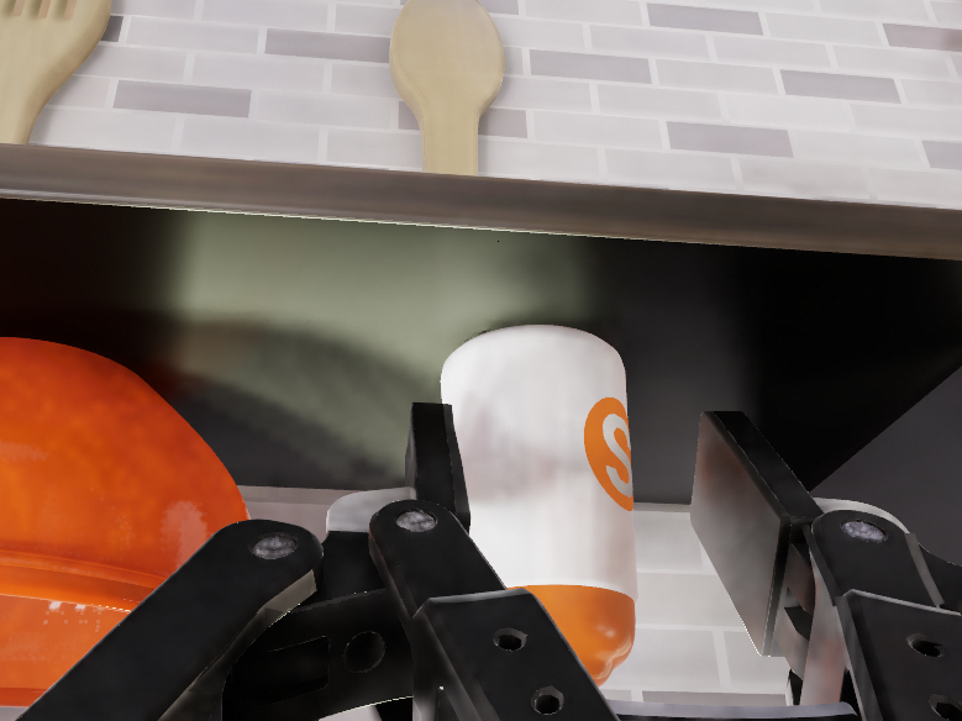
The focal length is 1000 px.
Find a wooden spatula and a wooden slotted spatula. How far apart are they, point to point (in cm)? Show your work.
Wooden spatula: at (432, 36), depth: about 33.6 cm
Wooden slotted spatula: at (62, 25), depth: about 32.1 cm
Offset across the image: about 11.9 cm
Depth offset = 33.6 - 32.1 = 1.5 cm
Distance = sqrt(offset across the image^2 + depth offset^2) = sqrt(11.9^2 + 1.5^2) = 12.0 cm
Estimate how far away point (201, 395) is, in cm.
21.0
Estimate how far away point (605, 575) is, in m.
0.16
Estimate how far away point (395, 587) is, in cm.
10.9
